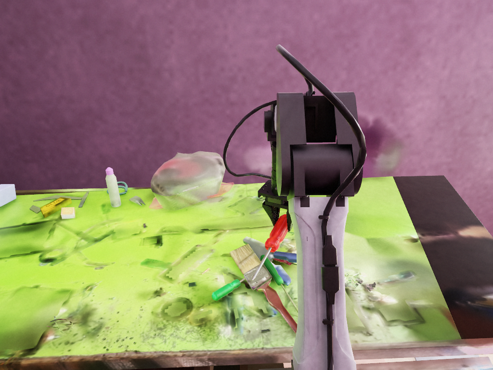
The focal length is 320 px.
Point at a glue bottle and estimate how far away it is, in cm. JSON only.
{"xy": [114, 197], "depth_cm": 98.3}
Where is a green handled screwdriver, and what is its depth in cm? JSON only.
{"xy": [270, 267], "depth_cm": 69.3}
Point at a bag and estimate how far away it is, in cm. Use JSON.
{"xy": [184, 183], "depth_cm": 96.6}
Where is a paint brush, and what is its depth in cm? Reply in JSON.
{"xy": [245, 253], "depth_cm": 73.5}
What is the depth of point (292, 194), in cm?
36.0
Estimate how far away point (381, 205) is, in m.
1.002
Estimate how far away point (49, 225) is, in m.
0.905
